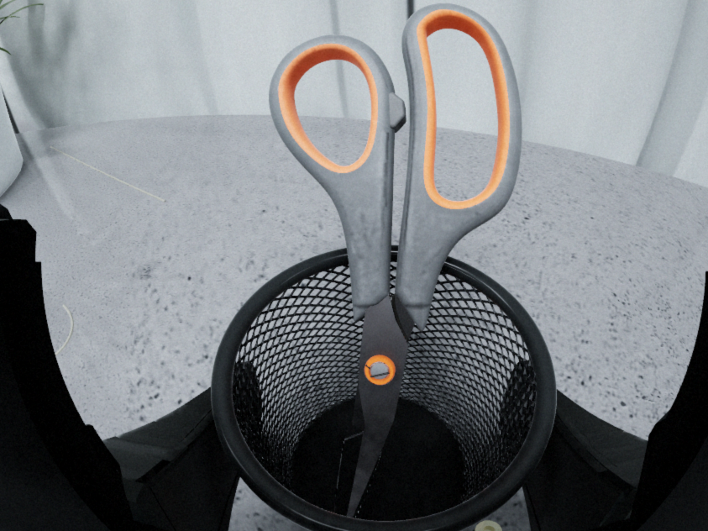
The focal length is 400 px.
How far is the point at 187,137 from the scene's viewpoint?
0.397 metres

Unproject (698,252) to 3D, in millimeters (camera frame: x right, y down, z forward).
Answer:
(297, -14, 252)

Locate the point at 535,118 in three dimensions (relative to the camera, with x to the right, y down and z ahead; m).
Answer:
(0.191, -0.159, 0.372)

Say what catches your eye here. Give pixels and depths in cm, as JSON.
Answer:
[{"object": "black mesh container", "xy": [439, 501], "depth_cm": 14.9}]

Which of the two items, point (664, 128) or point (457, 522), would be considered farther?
point (664, 128)

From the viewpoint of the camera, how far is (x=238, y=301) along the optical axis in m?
0.241

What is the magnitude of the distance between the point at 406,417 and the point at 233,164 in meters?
0.275

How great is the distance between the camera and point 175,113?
0.477 m

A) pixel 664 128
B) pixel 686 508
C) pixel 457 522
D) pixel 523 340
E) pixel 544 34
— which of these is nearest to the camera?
pixel 686 508

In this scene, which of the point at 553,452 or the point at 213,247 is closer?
the point at 553,452

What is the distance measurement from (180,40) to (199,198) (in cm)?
25.8

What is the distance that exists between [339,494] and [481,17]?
191 millimetres

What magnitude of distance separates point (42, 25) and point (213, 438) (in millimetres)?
669

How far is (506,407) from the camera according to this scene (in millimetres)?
119

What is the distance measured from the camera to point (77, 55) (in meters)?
0.428

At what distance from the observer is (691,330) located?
202 millimetres

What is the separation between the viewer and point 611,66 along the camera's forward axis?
1.035ft

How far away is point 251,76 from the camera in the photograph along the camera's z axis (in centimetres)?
43.5
